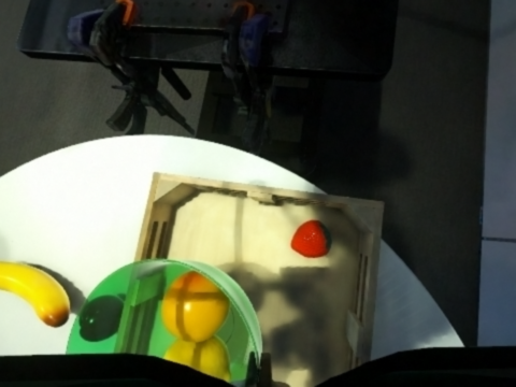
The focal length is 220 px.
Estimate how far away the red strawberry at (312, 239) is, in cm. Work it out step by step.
Real size ≈ 4.4 cm
Edge pixels: (296, 229), (328, 250)
Apparent size = sqrt((328 - 296)^2 + (250 - 229)^2) = 38 px
Distance from the camera = focal length * real size / apparent size = 220 * 4.4 / 38 = 25.5 cm
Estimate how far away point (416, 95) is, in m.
1.048
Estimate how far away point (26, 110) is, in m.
1.327
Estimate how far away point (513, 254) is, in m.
0.774
